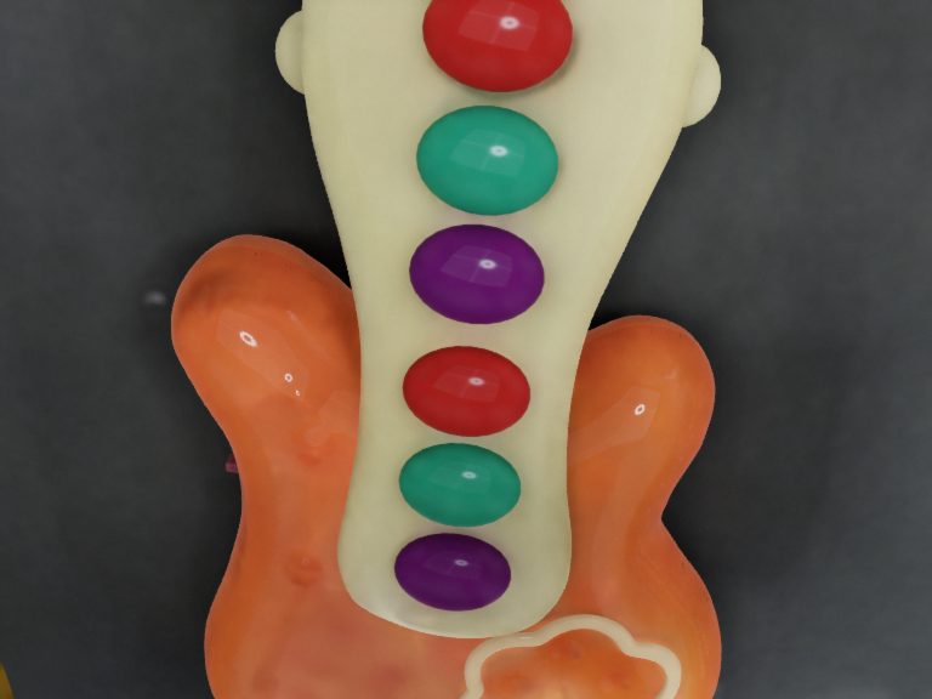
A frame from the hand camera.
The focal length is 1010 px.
left/right + up/down from the gripper axis to the surface at column 395, row 172
(A) 15 mm to the left, 30 mm down
(B) 15 mm to the left, 30 mm up
Answer: (B)
What is the separation between the fingertips and the surface at column 385, row 555?
(A) 62 mm
(B) 126 mm
(C) 15 mm
(D) 31 mm
Answer: (A)
How much distance separates the camera from the surface at column 670, row 95?
(A) 196 mm
(B) 122 mm
Answer: (B)
What horizontal-and-vertical displacement aligns the gripper with the surface at column 670, row 95?
(A) 19 mm to the right, 40 mm up
(B) 19 mm to the right, 40 mm down
Answer: (A)
Along the gripper's pointing direction, how far is the fingertip plane from the surface at column 395, row 172?
(A) 580 mm
(B) 265 mm
(C) 55 mm
(D) 121 mm
Answer: (C)
